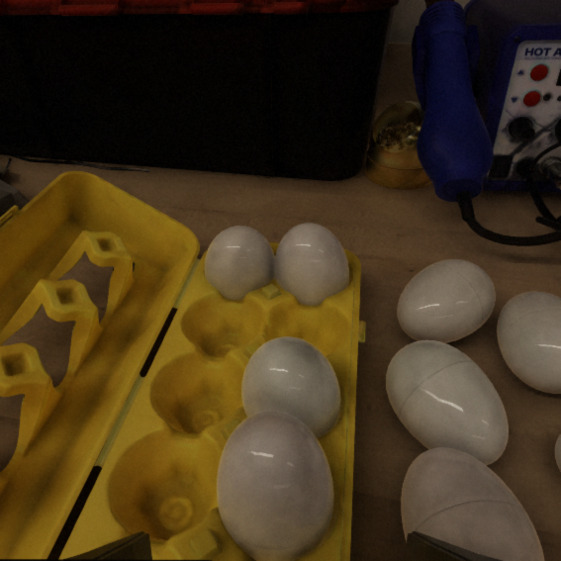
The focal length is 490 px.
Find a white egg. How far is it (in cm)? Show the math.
Location: (268, 497)
Edges: (216, 485), (333, 485)
Apparent size = 333 - 216 = 117 px
Real size: about 4.3 cm
Distance from the camera = focal length * real size / apparent size = 490 * 4.3 / 117 = 18.0 cm
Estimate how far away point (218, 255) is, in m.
0.285
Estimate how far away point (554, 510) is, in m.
0.212
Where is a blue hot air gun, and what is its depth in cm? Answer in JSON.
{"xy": [451, 145], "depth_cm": 34.9}
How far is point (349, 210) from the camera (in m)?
0.428
